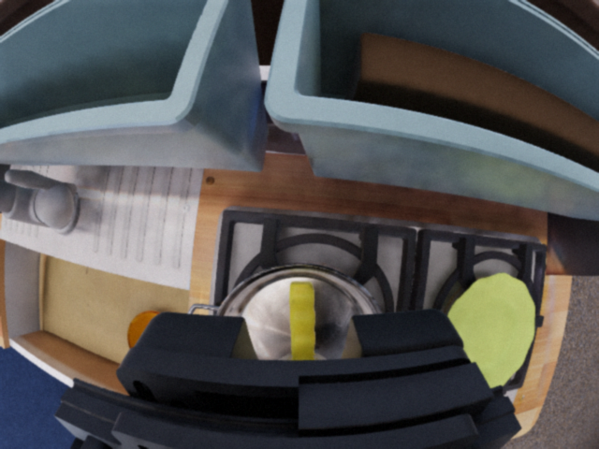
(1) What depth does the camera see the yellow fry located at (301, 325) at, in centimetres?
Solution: Looks like 13.8 centimetres.
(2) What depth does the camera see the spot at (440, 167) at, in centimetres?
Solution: Looks like 7.1 centimetres.
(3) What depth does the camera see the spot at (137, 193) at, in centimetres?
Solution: Looks like 20.8 centimetres.
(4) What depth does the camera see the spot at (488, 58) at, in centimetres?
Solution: Looks like 6.5 centimetres.
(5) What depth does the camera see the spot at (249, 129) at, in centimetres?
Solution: Looks like 10.0 centimetres.
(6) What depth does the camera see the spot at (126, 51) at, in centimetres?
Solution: Looks like 7.8 centimetres.
